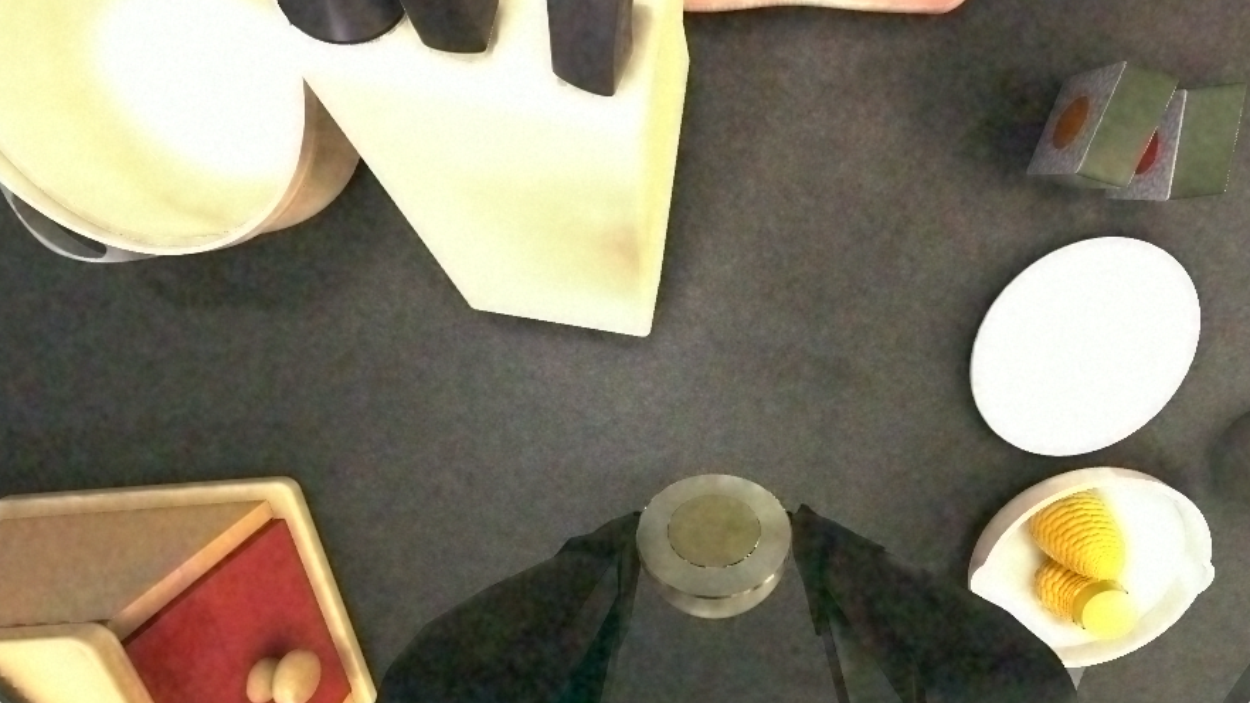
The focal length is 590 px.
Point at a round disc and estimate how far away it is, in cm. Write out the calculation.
Pixel: (749, 537)
Edges: (636, 546), (792, 546)
Size in the image = 792 - 636 = 156 px
Real size ≈ 3.7 cm
Distance = focal length × real size / size in the image = 590 × 3.7 / 156 = 14.0 cm
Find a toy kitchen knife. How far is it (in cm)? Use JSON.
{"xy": [461, 16], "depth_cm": 10.4}
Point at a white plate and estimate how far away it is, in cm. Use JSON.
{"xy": [1124, 339], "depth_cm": 27.2}
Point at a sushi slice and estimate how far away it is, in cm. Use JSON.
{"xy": [1089, 107], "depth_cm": 21.4}
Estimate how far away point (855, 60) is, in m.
0.23
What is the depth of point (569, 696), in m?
0.12
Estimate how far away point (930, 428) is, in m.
0.29
